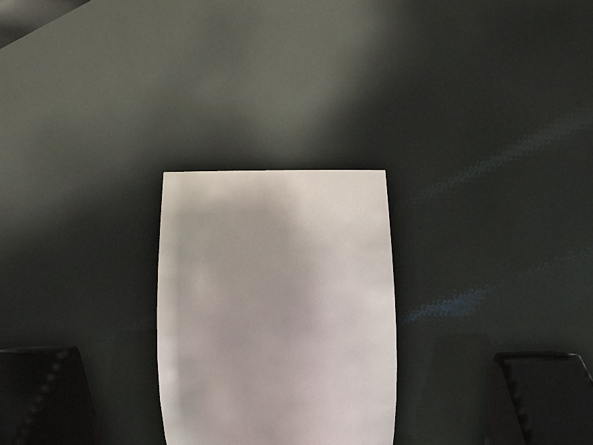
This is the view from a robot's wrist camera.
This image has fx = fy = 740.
The vertical component of pixel [386, 436]'s offset from the gripper axis, in the wrist image, is 1.1 cm down.
Measured at the fingertips, my distance to pixel [197, 218] is 2.8 cm.
The off-center distance of pixel [386, 436] from the gripper centerline is 1.1 cm to the right.
Pixel [320, 262] lies ahead of the gripper tips, along the gripper axis, by 1.9 cm.
